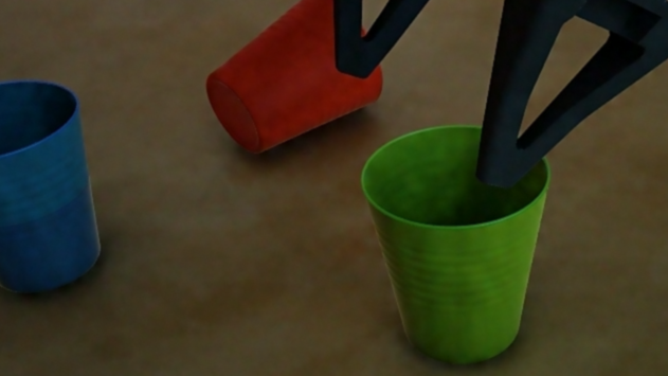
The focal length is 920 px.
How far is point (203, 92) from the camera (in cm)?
61.2
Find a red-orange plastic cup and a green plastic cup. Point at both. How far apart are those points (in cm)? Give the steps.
Red-orange plastic cup: at (312, 91), depth ≈ 52.6 cm
Green plastic cup: at (437, 196), depth ≈ 41.4 cm
Offset across the image ≈ 10.0 cm
Depth offset = 52.6 - 41.4 = 11.2 cm
Distance = √(offset across the image² + depth offset²) = √(10.0² + 11.2²) = 15.0 cm
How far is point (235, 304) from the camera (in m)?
0.438
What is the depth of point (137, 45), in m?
0.675
